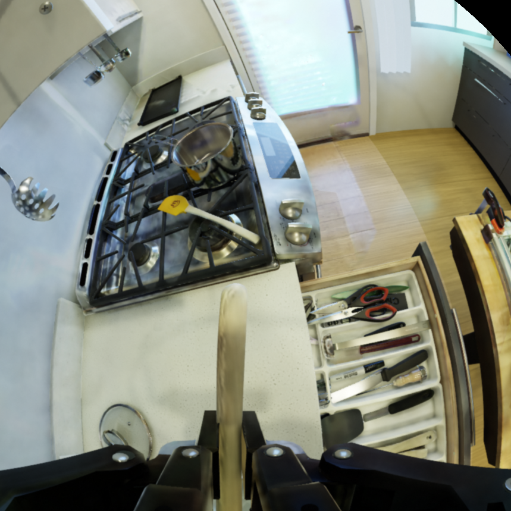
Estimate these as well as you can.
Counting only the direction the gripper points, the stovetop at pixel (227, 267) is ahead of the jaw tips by 16.3 inches.
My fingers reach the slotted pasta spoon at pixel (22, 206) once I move 11.8 inches to the left, 8.1 inches up and 6.2 inches forward.
